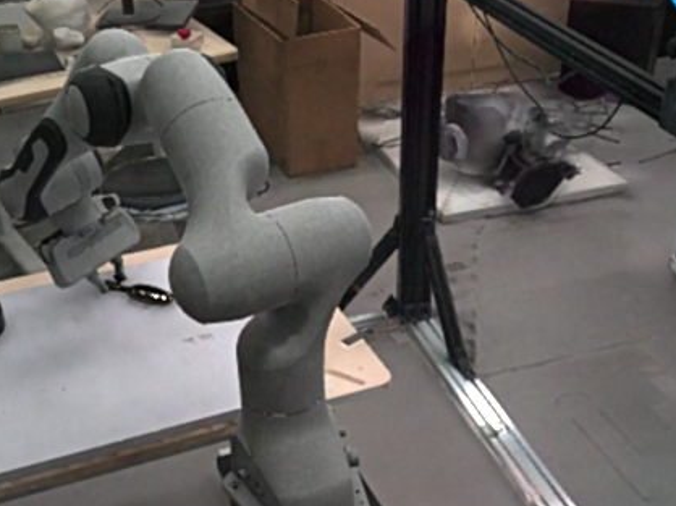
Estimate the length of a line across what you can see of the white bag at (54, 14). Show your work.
Physical size ≈ 16.5 cm
Edges: (34, 21), (87, 5)
Size in the image = √((87 − 34)² + (21 − 5)²) = 55 px
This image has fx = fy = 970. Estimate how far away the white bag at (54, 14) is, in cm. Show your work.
Distance from the camera = focal length × physical size ÷ size in the image = 970 × 16.5 ÷ 55 = 291.0 cm
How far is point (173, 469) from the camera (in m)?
2.33
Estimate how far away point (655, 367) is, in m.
2.61
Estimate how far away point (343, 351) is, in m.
1.63
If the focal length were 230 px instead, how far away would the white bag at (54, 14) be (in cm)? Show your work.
Distance from the camera = focal length × physical size ÷ size in the image = 230 × 16.5 ÷ 55 = 69.0 cm
